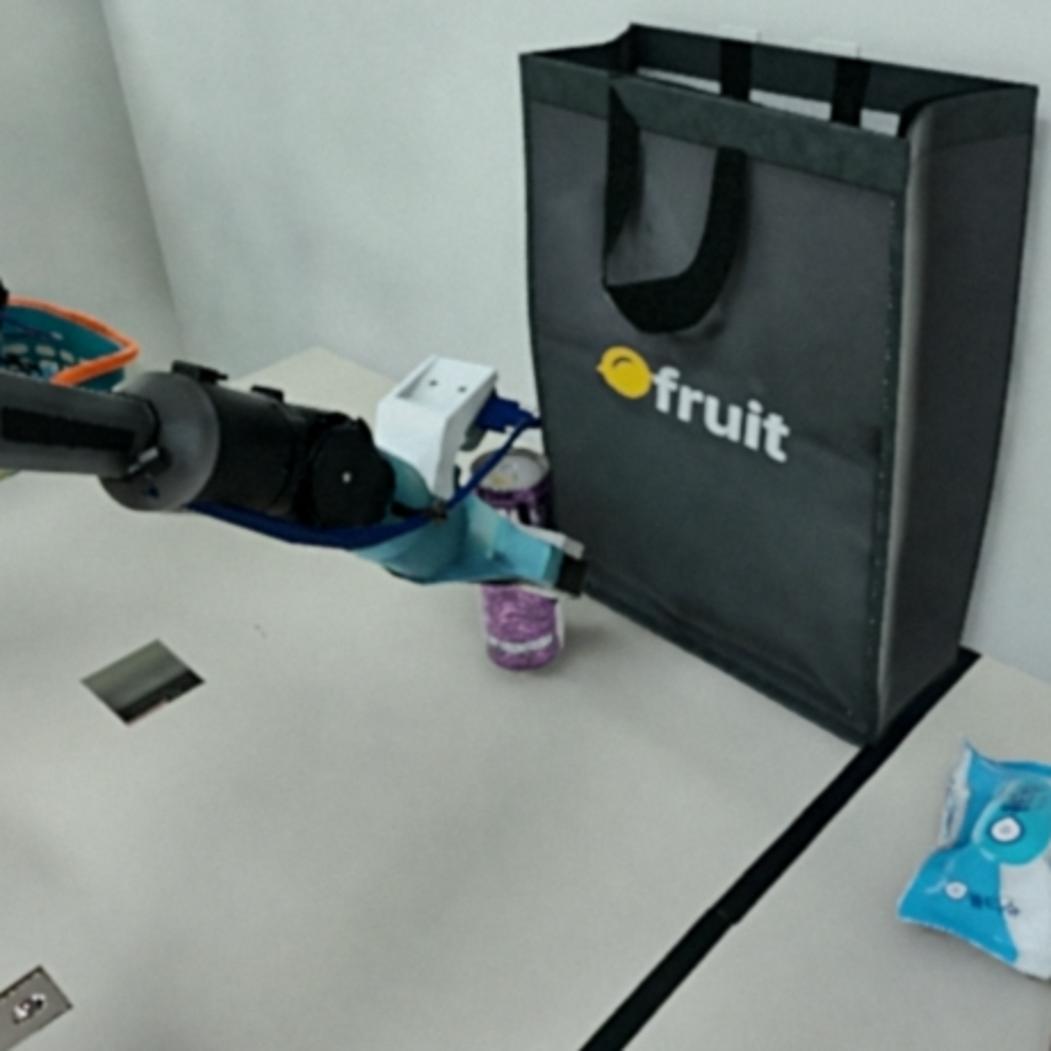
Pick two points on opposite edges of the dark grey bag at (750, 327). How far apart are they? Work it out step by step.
True size: about 42.0 cm
Edge pixels: (711, 665), (784, 46)
Size in the image = sqrt((784 - 711)^2 + (665 - 46)^2) = 623 px
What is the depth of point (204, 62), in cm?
120.2
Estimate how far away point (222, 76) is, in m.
1.189
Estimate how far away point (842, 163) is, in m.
0.569
